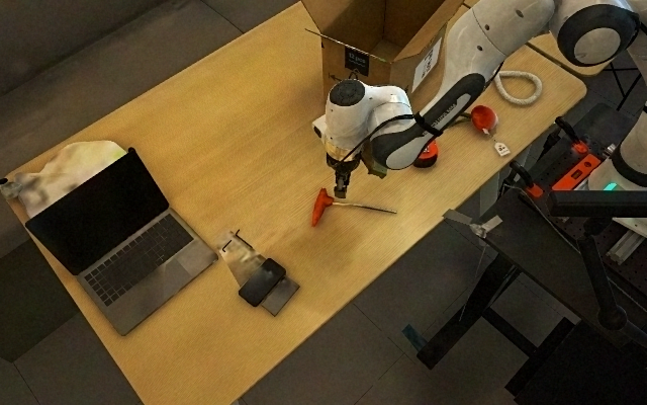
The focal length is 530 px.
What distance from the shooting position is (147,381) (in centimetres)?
118.1

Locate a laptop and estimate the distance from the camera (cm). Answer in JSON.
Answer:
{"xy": [81, 242], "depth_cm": 127.1}

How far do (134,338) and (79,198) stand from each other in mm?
345

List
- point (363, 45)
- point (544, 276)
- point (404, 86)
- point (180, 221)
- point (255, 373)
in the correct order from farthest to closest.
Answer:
1. point (363, 45)
2. point (404, 86)
3. point (180, 221)
4. point (544, 276)
5. point (255, 373)

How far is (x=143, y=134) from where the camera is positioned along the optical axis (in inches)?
60.65

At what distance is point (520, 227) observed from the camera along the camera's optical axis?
1.33m

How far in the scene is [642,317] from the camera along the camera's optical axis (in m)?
1.21

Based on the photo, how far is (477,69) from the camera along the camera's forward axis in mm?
939

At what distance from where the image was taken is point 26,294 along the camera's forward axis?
204.5 cm

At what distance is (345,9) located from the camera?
4.616 ft

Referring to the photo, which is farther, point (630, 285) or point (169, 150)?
point (169, 150)

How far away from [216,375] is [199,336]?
0.10m

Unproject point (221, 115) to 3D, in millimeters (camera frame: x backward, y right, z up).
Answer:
(-1570, -299, 255)

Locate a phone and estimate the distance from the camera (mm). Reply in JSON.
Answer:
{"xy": [258, 280], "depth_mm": 1287}

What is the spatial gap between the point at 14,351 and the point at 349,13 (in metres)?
1.93

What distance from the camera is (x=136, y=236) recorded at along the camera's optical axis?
135.5cm

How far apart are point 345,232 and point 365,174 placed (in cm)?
18.6

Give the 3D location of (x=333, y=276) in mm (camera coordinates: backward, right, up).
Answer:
(-1301, 23, -181)

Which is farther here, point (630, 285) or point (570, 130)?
point (570, 130)

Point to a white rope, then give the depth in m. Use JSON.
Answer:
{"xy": [510, 99], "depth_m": 1.566}
